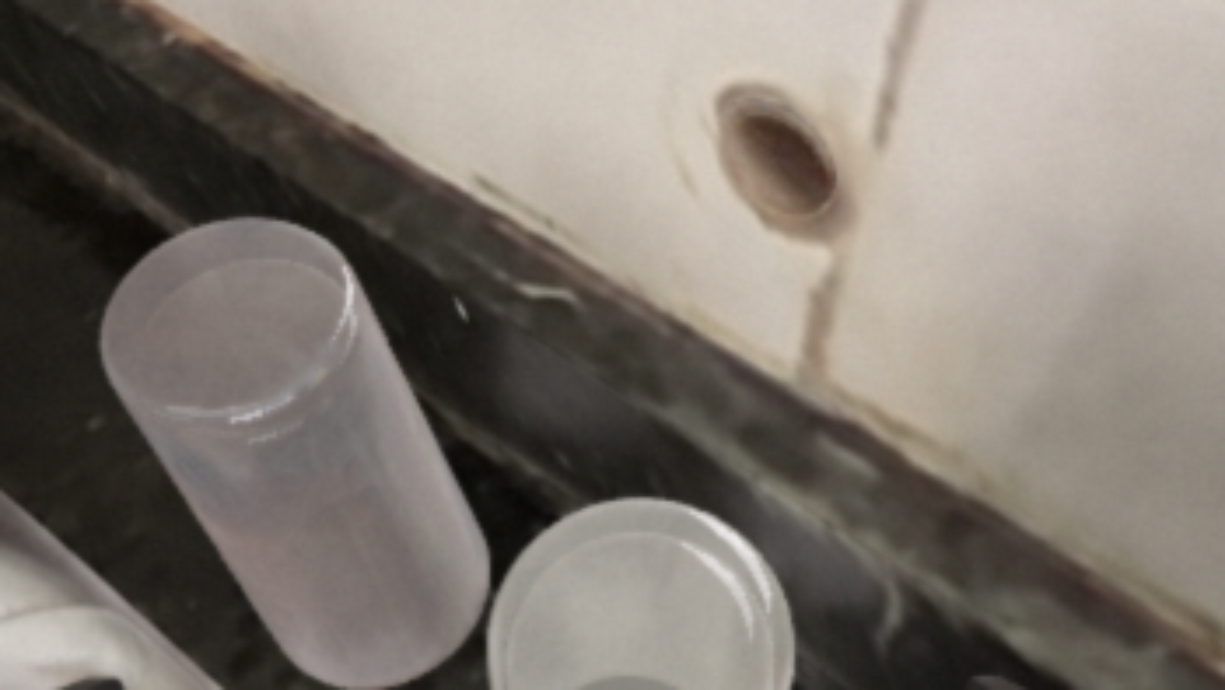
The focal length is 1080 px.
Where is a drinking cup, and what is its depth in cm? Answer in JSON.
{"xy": [379, 548], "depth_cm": 23.7}
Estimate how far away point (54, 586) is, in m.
0.433
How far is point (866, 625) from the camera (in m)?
0.248
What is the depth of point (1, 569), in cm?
42.8
